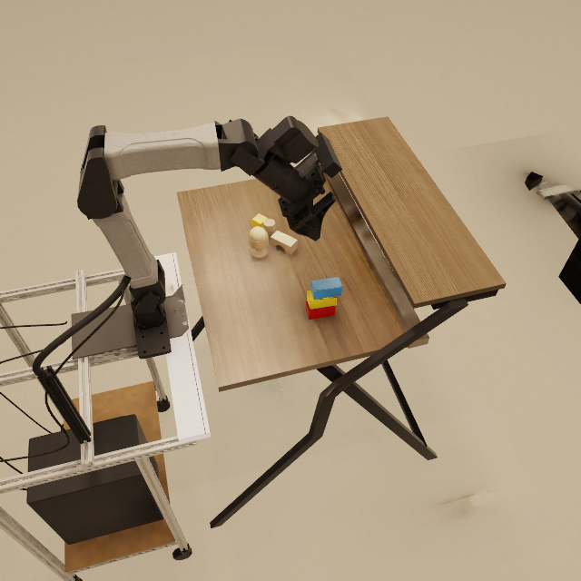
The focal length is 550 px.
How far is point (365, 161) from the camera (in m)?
1.377
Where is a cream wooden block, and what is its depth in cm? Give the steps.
Pixel: (281, 241)
Opposite edges: (271, 236), (296, 248)
Size in pixels = √((296 − 271)² + (248 − 236)²) = 28 px
Real size ≈ 7.0 cm
Depth = focal length × real size ÷ size in pixels = 550 × 7.0 ÷ 28 = 137.5 cm
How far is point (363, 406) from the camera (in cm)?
134.9
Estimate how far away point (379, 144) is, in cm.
142.3
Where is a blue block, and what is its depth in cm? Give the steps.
Pixel: (322, 284)
Opposite edges: (310, 290), (342, 285)
Size in pixels = √((342 − 310)² + (290 − 285)²) = 32 px
Real size ≈ 6.7 cm
Depth = focal length × real size ÷ size in pixels = 550 × 6.7 ÷ 32 = 115.2 cm
